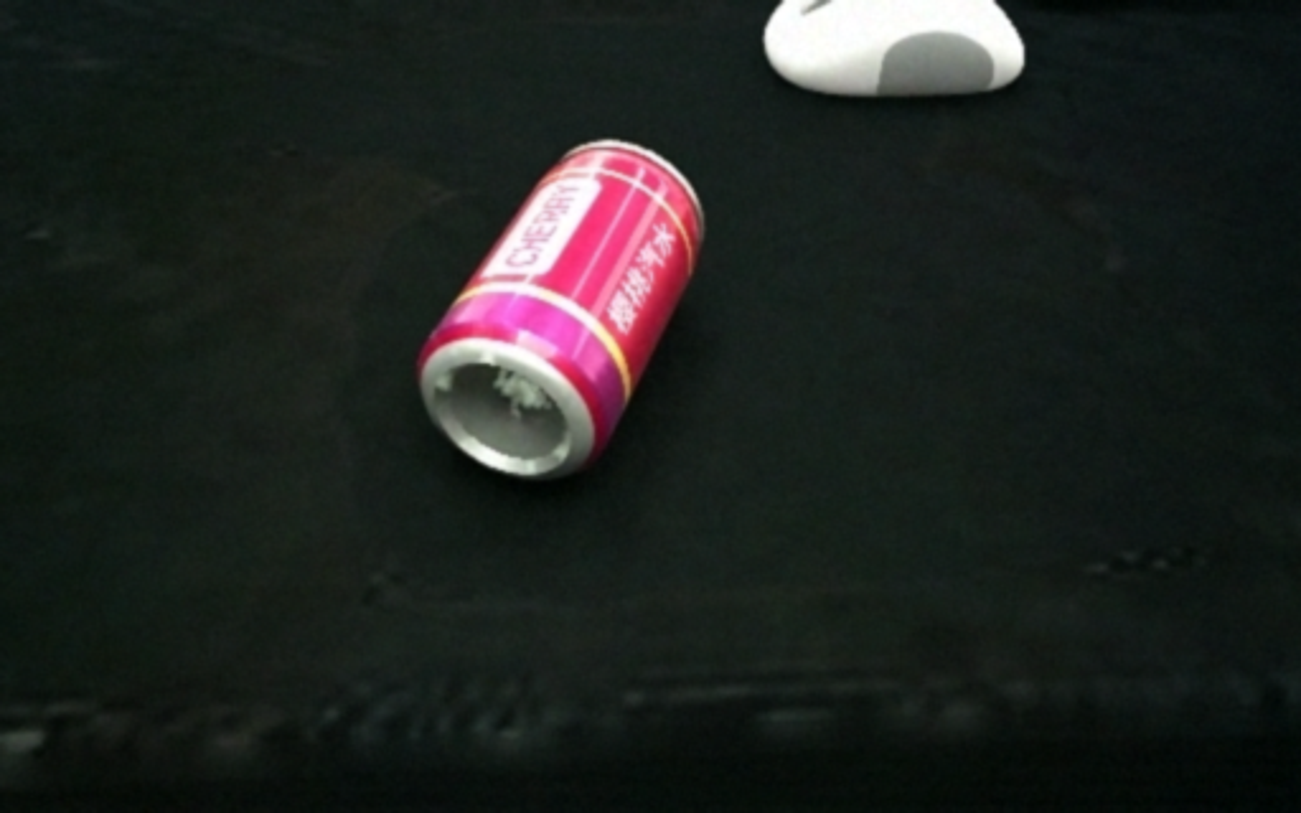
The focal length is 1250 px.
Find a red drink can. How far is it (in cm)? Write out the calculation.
Location: (514, 344)
Edges: (481, 264), (652, 353)
Apparent size = √((652 - 481)² + (353 - 264)²) = 193 px
Physical size ≈ 4.9 cm
Depth = focal length × physical size / apparent size = 1250 × 4.9 / 193 = 31.7 cm
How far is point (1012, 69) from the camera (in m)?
0.47
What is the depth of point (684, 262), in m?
0.34
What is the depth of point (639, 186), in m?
0.34
